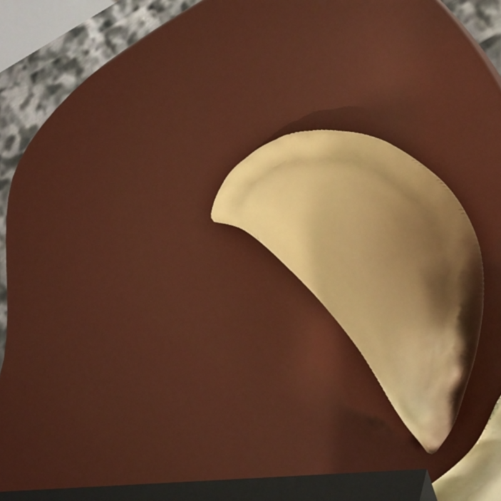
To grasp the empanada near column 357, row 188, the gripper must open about 4.5 cm.
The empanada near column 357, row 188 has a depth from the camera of 30.6 cm.
